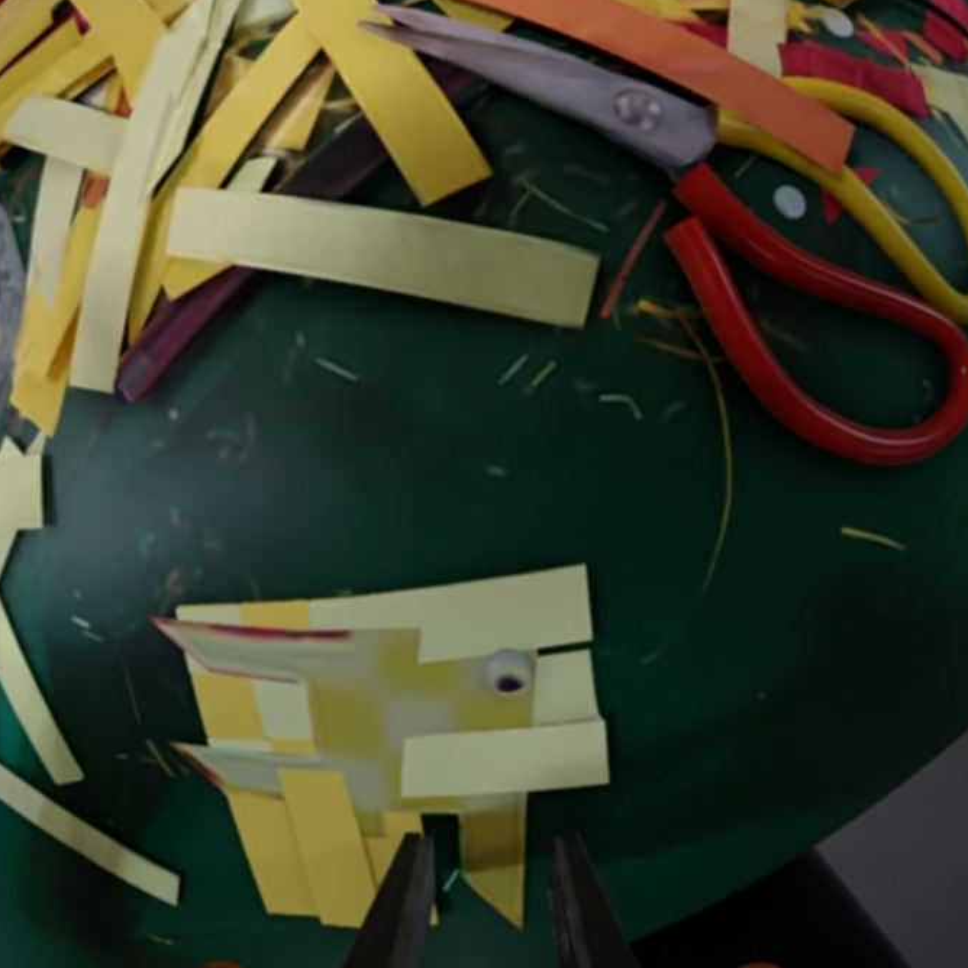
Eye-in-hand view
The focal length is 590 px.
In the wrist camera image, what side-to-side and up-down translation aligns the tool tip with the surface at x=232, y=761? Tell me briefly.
Just 7.2 cm to the left and 2.5 cm up.
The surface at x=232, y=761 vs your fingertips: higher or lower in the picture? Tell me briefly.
The surface at x=232, y=761 is higher in the picture.
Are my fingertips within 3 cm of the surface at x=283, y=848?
No.
